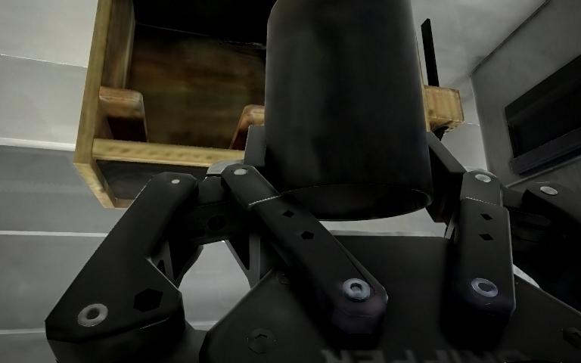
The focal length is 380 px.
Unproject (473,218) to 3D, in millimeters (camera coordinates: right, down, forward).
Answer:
(45, 9, 94)

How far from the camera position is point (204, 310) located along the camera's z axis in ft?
1.474

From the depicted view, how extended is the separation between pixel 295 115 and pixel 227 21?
29.5cm

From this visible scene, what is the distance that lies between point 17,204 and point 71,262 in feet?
0.290

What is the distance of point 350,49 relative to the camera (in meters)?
0.129

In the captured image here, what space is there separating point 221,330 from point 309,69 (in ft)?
0.301

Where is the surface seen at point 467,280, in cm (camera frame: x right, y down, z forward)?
(3.5, 2.0, 7.6)

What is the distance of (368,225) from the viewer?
1.815 feet

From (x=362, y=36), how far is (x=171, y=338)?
110 millimetres

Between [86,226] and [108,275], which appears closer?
[108,275]

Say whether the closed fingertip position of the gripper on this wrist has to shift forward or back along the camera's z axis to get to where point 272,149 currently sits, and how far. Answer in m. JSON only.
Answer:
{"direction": "back", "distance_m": 0.033}

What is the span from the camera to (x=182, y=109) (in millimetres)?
371

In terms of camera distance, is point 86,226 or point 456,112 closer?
point 456,112

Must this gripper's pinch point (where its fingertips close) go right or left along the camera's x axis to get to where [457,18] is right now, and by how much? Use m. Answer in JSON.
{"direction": "right", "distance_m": 0.157}

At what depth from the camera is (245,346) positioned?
6.8 cm

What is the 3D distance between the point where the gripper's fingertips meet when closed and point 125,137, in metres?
0.200

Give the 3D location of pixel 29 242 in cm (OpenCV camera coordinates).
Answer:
(-28.5, 6.6, 41.3)

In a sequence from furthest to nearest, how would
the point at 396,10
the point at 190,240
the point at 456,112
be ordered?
the point at 456,112
the point at 396,10
the point at 190,240

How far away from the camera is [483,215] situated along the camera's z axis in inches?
3.79

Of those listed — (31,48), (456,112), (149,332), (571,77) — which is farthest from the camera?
(31,48)

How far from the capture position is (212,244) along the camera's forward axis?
18.69 inches

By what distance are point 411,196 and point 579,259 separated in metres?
0.062

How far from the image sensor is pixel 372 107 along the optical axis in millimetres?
123

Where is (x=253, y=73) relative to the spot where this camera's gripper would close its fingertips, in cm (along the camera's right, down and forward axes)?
(-6.0, -9.9, 23.7)

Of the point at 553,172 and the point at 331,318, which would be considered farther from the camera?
the point at 553,172

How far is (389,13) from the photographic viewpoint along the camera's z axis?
0.137m
